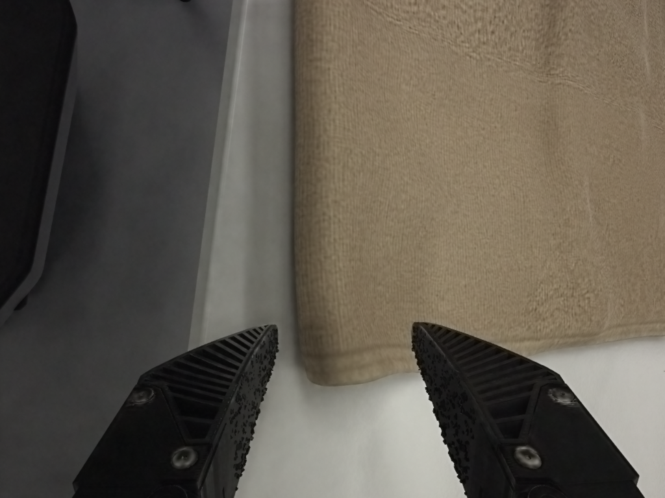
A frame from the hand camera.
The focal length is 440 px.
fingertips to the spot at <282, 246> along approach axis: 0.036 m
fingertips to the spot at <313, 104> along approach axis: 0.043 m
fingertips to the spot at <555, 362> along approach axis: 0.097 m
horizontal and vertical end effector correction for the spot at <282, 246>: Left 0.027 m / up 0.021 m
horizontal and vertical end effector correction for the spot at <555, 362>: Right 0.141 m / down 0.081 m
